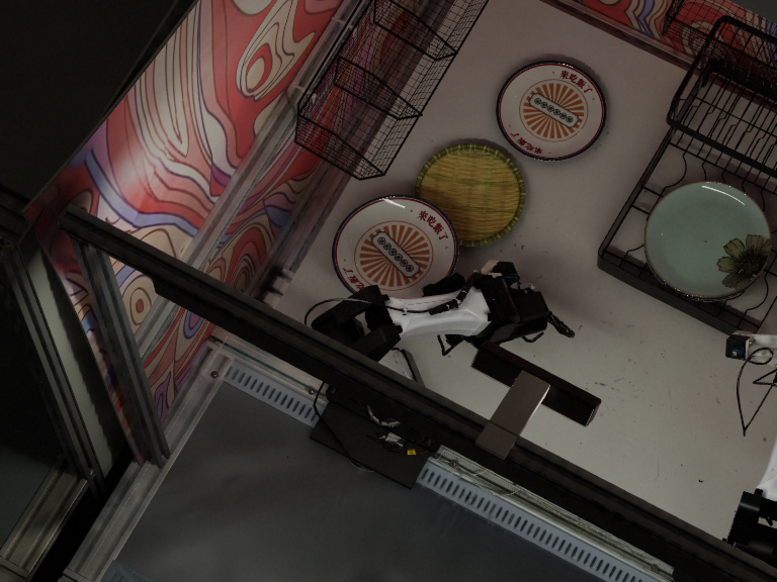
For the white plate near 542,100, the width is 0.18 metres.
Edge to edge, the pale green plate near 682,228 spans 0.20 metres.
